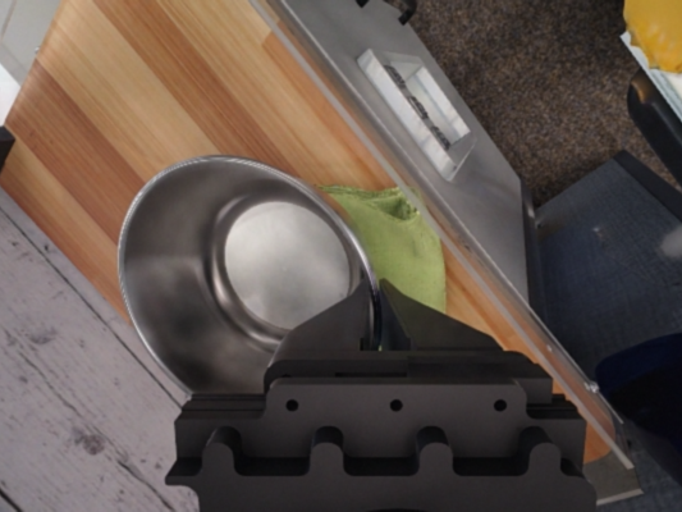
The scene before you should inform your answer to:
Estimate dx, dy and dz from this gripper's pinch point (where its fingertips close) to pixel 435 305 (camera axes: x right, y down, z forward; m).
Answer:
(0.037, 0.011, 0.052)

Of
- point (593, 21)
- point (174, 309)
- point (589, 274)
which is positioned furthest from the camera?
point (593, 21)

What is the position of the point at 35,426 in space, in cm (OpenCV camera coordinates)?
(-18.1, 10.1, 26.1)

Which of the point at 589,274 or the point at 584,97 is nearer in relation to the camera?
the point at 589,274

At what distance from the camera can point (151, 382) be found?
324 mm

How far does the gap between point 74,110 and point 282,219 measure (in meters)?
0.17

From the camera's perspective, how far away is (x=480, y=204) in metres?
0.36

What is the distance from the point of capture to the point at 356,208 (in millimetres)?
221

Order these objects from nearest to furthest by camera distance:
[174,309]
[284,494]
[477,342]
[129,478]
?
[284,494] → [477,342] → [174,309] → [129,478]

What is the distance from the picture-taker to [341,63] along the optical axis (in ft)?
0.90

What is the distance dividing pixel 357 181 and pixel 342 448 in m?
0.17

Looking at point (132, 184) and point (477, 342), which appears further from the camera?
point (132, 184)

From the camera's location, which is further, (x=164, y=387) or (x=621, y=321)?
(x=621, y=321)

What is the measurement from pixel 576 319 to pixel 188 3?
396 mm

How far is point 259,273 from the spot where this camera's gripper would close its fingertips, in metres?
0.07

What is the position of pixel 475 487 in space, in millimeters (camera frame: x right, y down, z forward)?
(25, 43, 78)

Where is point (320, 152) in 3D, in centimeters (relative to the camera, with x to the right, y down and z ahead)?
(-1.1, -5.5, 22.8)

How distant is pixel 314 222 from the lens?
20.0 cm

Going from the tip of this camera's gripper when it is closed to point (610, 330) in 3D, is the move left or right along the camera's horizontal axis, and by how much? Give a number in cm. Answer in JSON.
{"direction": "right", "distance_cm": 21.3}

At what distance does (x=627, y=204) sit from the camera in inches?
19.39

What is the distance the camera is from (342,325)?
0.12 m

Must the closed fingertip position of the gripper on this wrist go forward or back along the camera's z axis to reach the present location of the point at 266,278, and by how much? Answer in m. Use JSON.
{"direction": "forward", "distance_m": 0.042}

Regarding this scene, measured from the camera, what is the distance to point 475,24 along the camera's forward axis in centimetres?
63.2

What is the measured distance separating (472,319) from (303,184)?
133 millimetres

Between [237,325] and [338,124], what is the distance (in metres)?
0.12

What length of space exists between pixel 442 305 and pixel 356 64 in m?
0.18

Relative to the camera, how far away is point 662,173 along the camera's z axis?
0.61m
